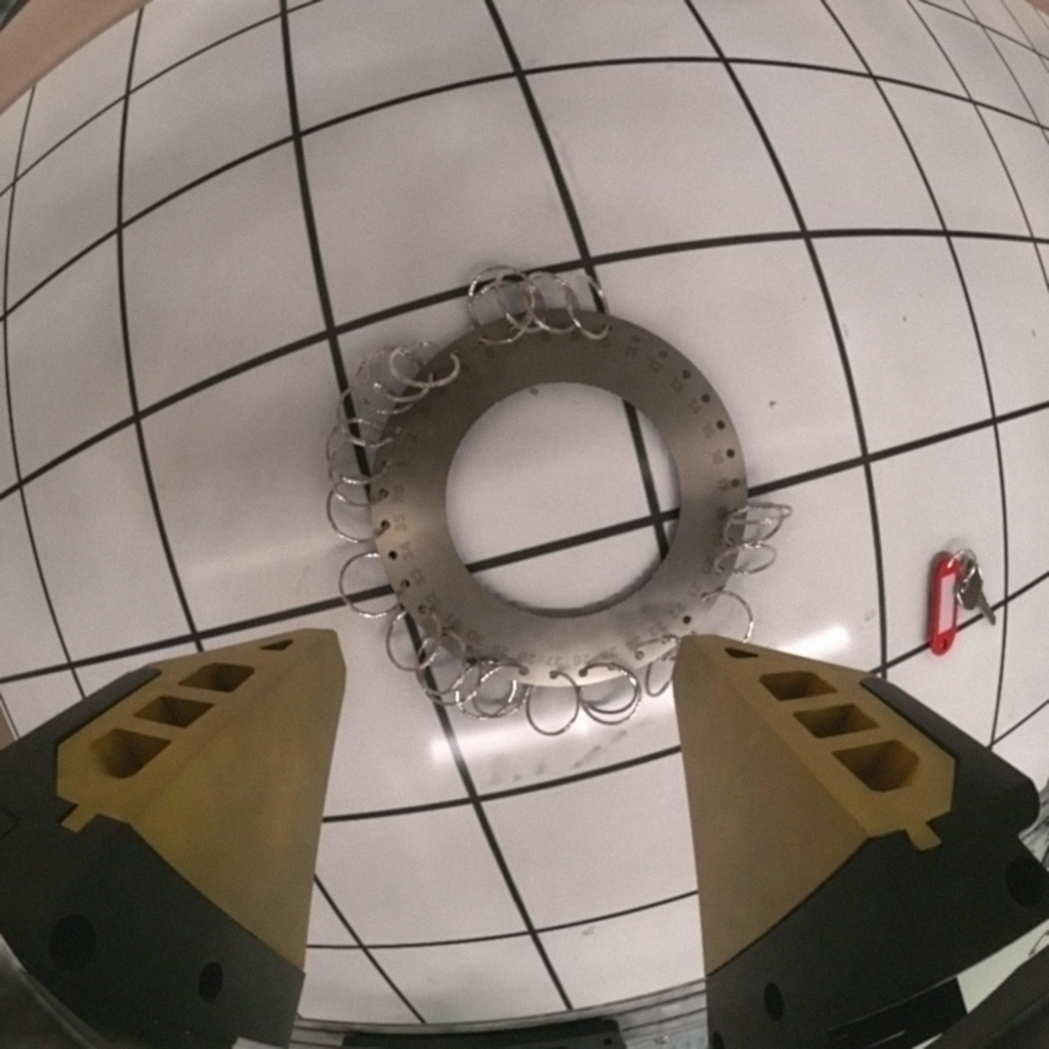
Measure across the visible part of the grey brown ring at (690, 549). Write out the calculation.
Real size ~ 14.4 cm
Edges: (397, 614), (711, 385)
Apparent size = sqrt((711 - 397)**2 + (614 - 385)**2) = 389 px
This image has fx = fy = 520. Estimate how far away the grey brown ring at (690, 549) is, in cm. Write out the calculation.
Depth = focal length * real size / apparent size = 520 * 14.4 / 389 = 19.2 cm
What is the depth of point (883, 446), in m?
0.19
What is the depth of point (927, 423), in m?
0.19
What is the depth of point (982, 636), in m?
0.20
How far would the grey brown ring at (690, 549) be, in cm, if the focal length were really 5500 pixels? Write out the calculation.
Depth = focal length * real size / apparent size = 5500 * 14.4 / 389 = 203.6 cm
